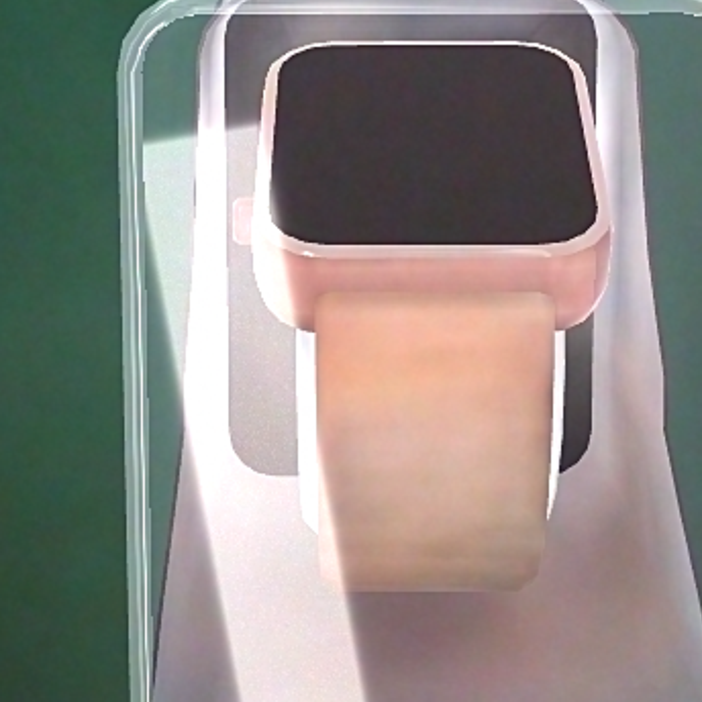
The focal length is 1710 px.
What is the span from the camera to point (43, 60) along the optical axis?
0.296m

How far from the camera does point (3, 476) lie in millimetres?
313

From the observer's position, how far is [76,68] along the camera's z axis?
296 millimetres

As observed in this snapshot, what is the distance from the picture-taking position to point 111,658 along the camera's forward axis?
0.320m

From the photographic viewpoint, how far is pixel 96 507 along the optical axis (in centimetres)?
31.4

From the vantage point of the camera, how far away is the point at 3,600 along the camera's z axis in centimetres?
31.8

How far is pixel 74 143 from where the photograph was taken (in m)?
0.299

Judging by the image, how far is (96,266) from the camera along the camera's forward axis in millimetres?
304
